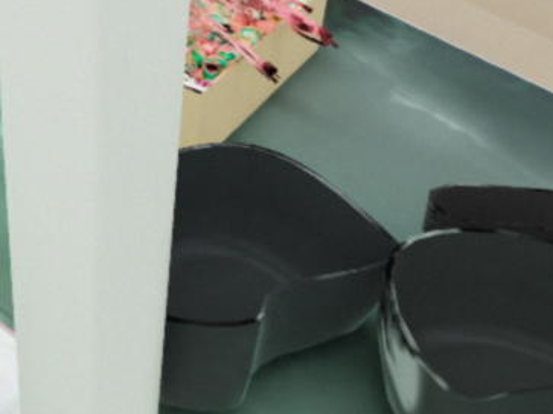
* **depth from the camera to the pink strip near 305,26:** 58 cm
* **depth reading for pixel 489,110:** 65 cm
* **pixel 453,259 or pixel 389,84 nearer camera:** pixel 453,259
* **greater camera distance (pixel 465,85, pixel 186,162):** pixel 465,85
